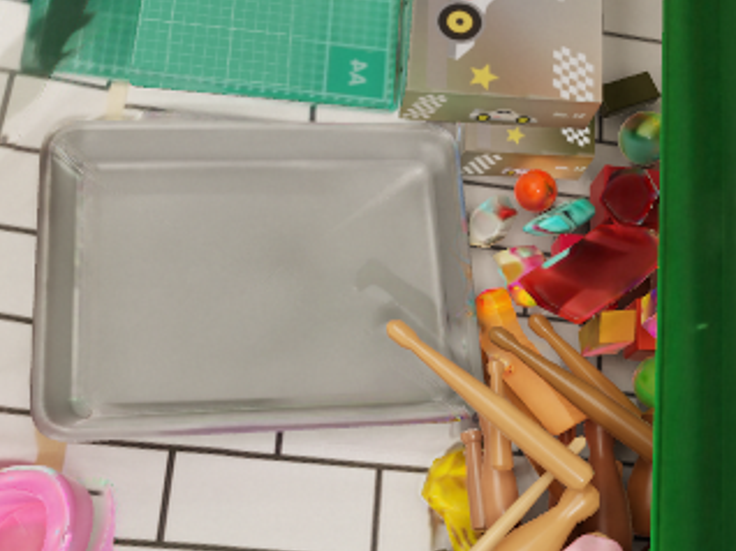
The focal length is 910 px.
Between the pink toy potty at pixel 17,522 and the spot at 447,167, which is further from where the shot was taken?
Between the spot at 447,167 and the pink toy potty at pixel 17,522, the greater distance from the camera belongs to the spot at 447,167.

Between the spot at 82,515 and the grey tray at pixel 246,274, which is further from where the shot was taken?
Between the grey tray at pixel 246,274 and the spot at 82,515, the greater distance from the camera belongs to the grey tray at pixel 246,274.

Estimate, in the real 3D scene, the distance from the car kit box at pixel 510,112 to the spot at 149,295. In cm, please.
distance from the car kit box at pixel 510,112 to the spot at 149,295 is roughly 32 cm

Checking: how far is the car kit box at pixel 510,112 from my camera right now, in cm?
The estimated depth of the car kit box at pixel 510,112 from the camera is 73 cm.

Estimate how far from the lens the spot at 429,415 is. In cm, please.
The depth of the spot at 429,415 is 67 cm.

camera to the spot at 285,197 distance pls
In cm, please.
From the viewpoint of this photo, the spot at 285,197 is 75 cm away.

